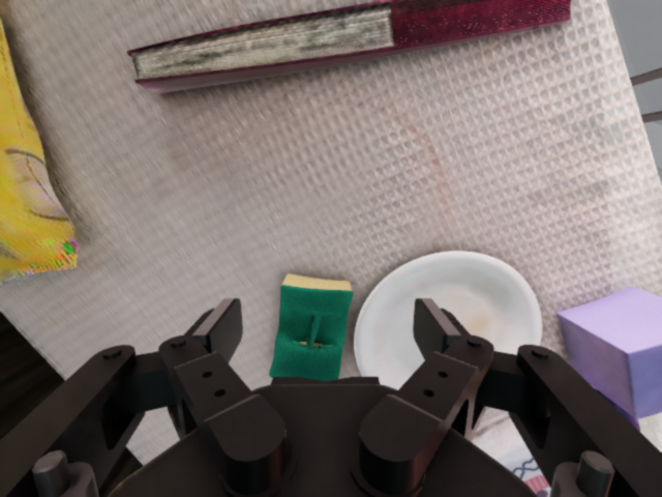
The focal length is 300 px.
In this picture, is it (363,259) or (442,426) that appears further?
(363,259)

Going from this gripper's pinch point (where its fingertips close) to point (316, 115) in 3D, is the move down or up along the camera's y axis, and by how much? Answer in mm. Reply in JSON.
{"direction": "up", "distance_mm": 141}

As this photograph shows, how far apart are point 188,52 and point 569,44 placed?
0.944ft

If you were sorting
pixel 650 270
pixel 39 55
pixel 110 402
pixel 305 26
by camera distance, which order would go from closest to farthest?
pixel 110 402 < pixel 305 26 < pixel 39 55 < pixel 650 270

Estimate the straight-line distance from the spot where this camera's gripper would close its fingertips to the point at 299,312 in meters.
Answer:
0.104

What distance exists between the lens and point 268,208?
0.867ft

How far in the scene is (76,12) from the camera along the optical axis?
228mm

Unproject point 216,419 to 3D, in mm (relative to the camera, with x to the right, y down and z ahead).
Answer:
(-23, 35, 61)

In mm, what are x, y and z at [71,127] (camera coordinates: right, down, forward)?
(-216, -100, 249)

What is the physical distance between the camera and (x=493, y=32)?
0.732 ft

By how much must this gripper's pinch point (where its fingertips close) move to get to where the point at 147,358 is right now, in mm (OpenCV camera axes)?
(-61, 6, -52)

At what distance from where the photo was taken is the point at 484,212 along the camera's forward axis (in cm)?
26.5

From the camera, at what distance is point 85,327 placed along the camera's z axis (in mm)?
293

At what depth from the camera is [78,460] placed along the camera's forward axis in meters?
0.071

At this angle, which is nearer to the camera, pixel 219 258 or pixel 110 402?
pixel 110 402

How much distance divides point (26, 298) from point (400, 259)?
356mm

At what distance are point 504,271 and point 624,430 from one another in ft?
0.708

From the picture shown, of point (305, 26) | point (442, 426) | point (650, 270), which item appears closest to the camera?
point (442, 426)

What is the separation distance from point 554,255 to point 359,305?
0.185 metres

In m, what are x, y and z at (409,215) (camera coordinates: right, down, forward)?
(0.069, -0.029, 0.266)

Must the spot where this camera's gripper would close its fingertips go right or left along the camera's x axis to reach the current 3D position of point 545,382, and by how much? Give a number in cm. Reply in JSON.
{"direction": "right", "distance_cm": 6.1}

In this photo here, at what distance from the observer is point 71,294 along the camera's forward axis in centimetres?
28.4

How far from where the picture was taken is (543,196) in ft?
0.858

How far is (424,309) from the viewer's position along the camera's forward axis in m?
0.131

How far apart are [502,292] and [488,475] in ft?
0.819

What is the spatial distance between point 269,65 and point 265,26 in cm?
2.5
